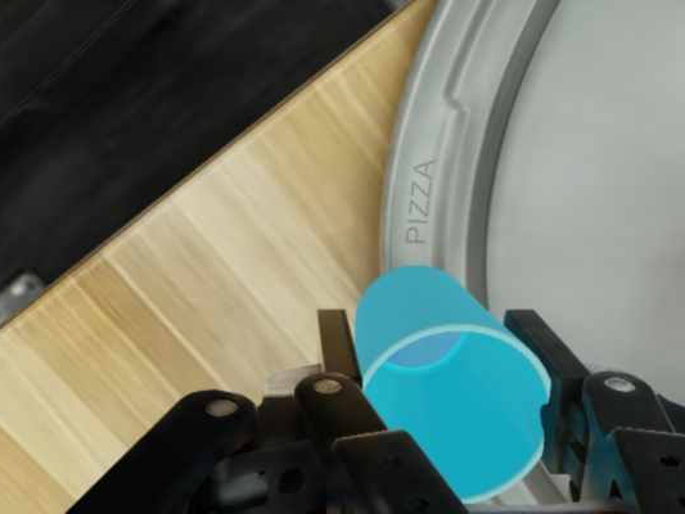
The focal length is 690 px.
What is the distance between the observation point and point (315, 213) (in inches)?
8.17

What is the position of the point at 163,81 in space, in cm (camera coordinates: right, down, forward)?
(-23.5, -23.1, 90.2)

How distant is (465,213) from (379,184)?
0.027 m

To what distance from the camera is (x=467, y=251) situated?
0.665ft

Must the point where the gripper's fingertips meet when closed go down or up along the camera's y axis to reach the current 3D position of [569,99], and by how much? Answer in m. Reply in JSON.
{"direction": "up", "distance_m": 0.067}

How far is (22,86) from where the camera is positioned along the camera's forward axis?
81.7 cm

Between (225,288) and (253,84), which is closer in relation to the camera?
(225,288)

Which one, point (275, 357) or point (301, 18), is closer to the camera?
point (275, 357)

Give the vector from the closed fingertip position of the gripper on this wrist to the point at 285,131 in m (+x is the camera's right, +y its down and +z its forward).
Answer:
(-0.036, -0.058, 0.029)

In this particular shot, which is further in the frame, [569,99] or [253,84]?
[253,84]

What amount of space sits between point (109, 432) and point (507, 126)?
158 millimetres

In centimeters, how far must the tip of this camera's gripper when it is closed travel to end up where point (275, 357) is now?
6.5

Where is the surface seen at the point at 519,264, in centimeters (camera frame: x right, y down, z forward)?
(5.4, 0.2, 21.2)

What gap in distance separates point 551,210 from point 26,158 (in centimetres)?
87.4

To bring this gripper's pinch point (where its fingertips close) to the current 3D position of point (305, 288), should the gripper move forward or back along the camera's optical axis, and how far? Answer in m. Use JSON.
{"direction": "forward", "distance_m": 0.043}

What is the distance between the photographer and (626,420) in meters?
0.114

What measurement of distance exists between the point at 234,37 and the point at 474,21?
763 millimetres

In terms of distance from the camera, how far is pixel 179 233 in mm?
207

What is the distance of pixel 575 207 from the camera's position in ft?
0.683

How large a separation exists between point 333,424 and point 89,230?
91.7 cm

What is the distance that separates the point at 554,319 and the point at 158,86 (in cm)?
79.0

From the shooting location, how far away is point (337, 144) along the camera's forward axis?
0.202m

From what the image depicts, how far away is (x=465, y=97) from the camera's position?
0.190 meters

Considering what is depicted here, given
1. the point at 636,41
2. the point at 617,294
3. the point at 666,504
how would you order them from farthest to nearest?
the point at 617,294 → the point at 636,41 → the point at 666,504

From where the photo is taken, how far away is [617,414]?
0.380ft

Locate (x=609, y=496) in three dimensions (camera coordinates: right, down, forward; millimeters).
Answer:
(39, 35, 103)

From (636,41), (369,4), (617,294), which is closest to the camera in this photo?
(636,41)
